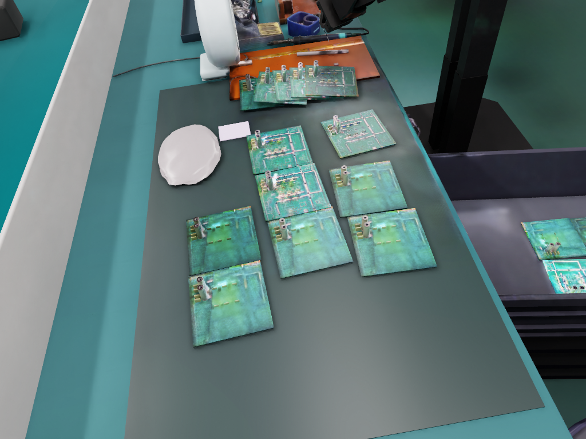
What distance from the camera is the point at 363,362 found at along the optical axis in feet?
2.025

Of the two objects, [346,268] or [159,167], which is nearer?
[346,268]

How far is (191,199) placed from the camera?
85.6 cm

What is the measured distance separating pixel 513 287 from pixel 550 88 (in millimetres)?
1570

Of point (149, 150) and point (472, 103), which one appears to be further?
point (472, 103)

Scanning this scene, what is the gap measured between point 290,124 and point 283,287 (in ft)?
1.379

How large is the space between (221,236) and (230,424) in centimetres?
31.7

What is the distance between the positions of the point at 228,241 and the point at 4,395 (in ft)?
1.245

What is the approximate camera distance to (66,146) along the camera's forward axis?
2.805 feet

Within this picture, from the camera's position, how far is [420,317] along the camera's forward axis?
65.4 centimetres

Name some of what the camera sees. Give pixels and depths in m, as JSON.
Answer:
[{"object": "green circuit board", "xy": [345, 138], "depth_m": 0.927}]

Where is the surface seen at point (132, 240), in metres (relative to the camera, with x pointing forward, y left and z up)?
(0.804, 0.293, -0.039)

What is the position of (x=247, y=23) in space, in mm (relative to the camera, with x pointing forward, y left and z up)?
(1216, 125, 542)

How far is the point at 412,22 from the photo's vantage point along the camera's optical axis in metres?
2.751

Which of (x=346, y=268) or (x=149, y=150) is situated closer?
(x=346, y=268)

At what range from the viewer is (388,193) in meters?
0.815

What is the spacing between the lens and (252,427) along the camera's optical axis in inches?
22.60

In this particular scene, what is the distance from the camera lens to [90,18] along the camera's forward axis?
1.099 metres
